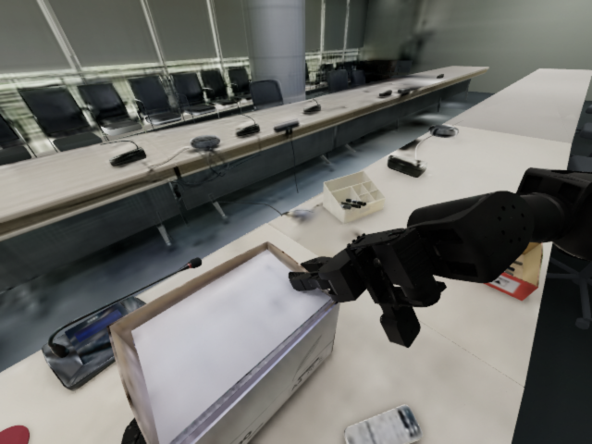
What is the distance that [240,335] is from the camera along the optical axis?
14.67 inches

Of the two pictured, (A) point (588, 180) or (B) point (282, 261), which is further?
(B) point (282, 261)

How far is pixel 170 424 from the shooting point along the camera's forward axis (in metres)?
0.282

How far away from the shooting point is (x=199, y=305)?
437 millimetres

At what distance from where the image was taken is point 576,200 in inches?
12.94

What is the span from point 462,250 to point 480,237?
0.069ft

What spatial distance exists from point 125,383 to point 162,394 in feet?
0.185

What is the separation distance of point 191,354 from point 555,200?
1.970 feet

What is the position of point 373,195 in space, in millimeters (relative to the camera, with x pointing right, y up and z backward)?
(344, 117, -1022)

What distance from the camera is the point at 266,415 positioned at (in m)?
0.436

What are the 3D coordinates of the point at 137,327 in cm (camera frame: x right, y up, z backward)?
(-28.4, -19.0, -41.1)

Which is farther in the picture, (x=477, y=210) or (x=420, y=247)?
(x=420, y=247)

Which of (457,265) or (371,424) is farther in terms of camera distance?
(371,424)

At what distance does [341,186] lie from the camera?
41.30 inches

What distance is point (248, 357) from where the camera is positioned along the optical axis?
1.112 feet

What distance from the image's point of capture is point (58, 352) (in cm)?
52.0

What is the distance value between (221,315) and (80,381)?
1.338 feet
